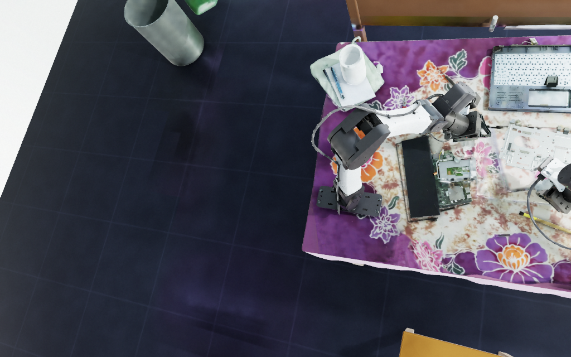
In the actual world, the laptop case at x=518, y=90 is how far from the grey container at x=163, y=19? Round it. Answer: 181cm
How far away does the grey container sit from the point where this was shot? Round it. Answer: 228cm
Tell which is farther away: the laptop case or the pale green cloth at x=317, y=73. Answer: the pale green cloth
need width of the white hollow cylinder
Round it. Answer: 8cm
How far would I have to move to get from the motherboard at x=459, y=189 to the white hollow cylinder at x=347, y=57 in a straight line? Round it. Answer: 55cm
